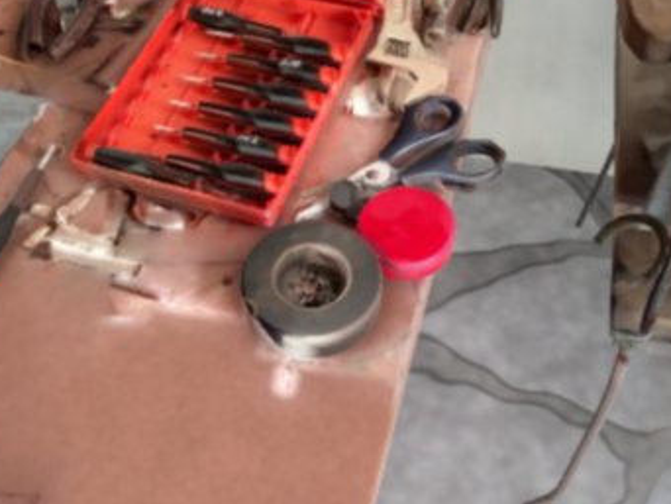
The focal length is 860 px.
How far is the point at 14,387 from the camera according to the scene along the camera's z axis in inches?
18.00

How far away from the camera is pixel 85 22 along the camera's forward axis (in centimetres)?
60.3

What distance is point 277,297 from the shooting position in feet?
1.505

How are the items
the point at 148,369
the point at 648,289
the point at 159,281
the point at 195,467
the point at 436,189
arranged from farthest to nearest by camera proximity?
the point at 648,289, the point at 436,189, the point at 159,281, the point at 148,369, the point at 195,467

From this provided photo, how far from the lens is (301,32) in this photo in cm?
60.3

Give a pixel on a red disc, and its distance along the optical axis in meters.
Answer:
(416, 214), 0.496 meters

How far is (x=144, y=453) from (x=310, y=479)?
8.7 cm

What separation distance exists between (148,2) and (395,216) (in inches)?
10.58

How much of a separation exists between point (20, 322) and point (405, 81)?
0.290m

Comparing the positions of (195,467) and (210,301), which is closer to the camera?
(195,467)

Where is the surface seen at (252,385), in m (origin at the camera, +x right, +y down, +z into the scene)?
(-0.045, 0.072, 0.456)

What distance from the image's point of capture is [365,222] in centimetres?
49.4

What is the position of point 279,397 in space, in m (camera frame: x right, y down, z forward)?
(-0.030, 0.077, 0.452)

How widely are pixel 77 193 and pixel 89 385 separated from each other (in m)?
0.134

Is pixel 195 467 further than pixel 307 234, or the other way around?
pixel 307 234

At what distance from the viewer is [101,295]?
19.25 inches

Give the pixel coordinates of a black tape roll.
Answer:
(318, 240)

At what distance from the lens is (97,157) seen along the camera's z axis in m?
0.526

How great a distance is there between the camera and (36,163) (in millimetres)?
544
